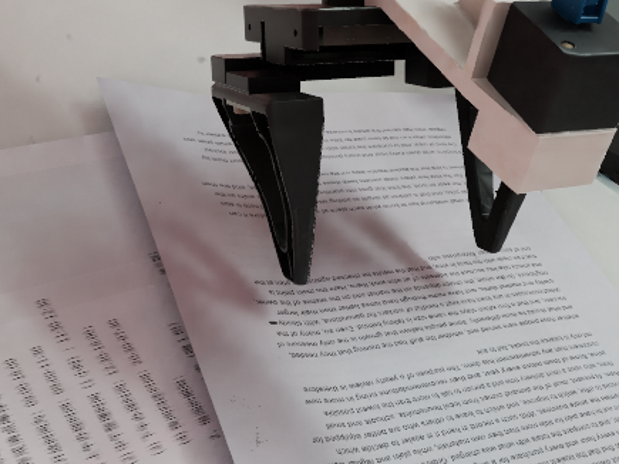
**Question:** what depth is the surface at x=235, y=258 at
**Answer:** ~0.361 m

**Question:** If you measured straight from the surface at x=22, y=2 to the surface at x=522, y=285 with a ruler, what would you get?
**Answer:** ~0.298 m

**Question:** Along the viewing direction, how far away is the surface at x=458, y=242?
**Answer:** ~0.407 m

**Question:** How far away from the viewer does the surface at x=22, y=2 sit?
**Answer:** ~0.484 m

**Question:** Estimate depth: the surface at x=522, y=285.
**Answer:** ~0.394 m

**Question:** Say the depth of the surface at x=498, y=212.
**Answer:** ~0.355 m

